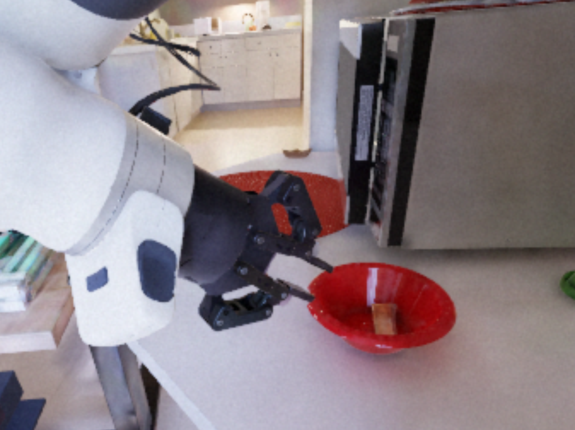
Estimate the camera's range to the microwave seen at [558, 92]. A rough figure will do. 18 in
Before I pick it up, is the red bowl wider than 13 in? no
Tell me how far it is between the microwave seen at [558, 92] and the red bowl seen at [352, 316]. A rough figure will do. 13 in
